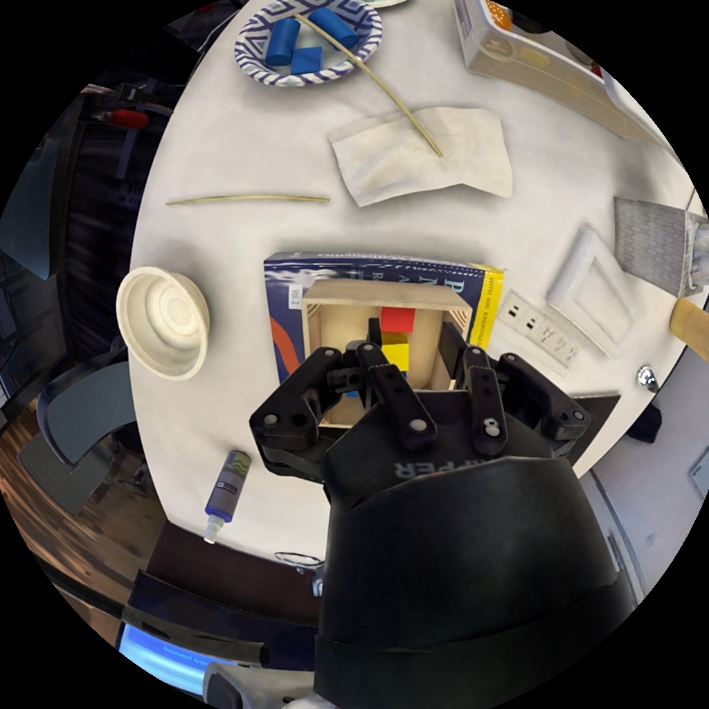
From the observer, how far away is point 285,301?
25.3cm

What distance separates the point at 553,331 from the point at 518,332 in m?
0.065

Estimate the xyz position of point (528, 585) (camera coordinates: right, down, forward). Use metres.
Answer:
(0.024, 0.032, 0.020)

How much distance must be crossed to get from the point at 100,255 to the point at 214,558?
1705 mm

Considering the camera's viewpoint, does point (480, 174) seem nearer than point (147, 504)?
Yes

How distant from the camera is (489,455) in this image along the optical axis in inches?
2.77

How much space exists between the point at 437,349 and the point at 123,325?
15.70 inches

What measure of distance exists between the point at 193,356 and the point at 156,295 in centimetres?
10.4

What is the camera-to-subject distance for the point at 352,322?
0.853 ft

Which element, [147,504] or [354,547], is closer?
[354,547]

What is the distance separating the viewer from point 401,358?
0.243 meters

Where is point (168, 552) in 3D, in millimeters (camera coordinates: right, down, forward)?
(-805, 856, 693)

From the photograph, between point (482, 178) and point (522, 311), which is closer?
point (482, 178)

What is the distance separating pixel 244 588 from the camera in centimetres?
73.7

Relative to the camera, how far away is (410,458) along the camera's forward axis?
0.072 meters

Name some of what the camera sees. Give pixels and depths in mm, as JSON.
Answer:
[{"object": "tissue box", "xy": [626, 244], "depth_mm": 196}, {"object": "white napkin", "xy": [370, 146], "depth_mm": 201}, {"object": "white rectangular tray", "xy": [593, 296], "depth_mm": 258}, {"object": "chair", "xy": [109, 408], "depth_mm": 586}, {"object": "white bowl", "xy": [176, 347], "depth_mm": 319}]

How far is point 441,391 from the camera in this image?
0.100m

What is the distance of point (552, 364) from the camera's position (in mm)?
328
